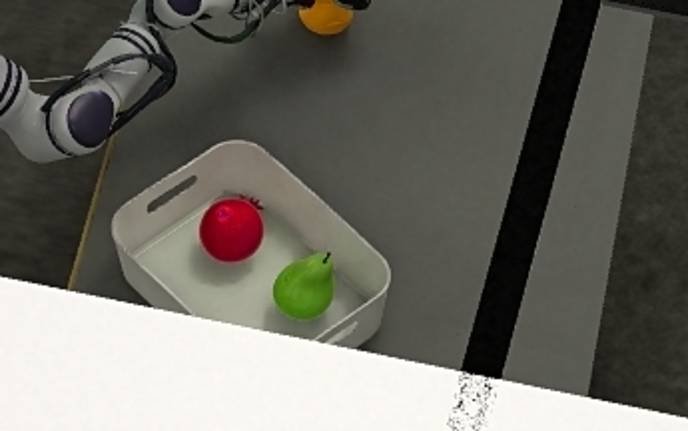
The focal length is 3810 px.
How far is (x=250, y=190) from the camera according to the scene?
4511 mm

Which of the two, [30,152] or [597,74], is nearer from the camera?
[30,152]

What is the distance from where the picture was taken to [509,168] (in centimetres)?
454.9

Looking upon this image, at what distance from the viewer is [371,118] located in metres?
4.592

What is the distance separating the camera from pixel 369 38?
15.305ft

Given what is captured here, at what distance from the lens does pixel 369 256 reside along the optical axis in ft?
14.355

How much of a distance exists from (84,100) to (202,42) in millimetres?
434

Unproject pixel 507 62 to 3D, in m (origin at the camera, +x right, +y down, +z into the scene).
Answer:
(0.199, -0.186, 4.644)

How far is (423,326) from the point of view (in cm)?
441.2

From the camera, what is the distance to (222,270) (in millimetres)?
4454

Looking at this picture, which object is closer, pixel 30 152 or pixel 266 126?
pixel 30 152

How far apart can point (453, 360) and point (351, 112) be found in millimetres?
378

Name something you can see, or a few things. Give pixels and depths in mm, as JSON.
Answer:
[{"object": "green pear", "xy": [312, 290], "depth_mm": 4362}]

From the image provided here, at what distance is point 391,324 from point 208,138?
346mm

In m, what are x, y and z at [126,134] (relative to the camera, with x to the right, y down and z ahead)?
(-0.260, -0.097, 4.575)

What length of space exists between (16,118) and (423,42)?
2.094 feet

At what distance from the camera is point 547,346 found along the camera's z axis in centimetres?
439.7
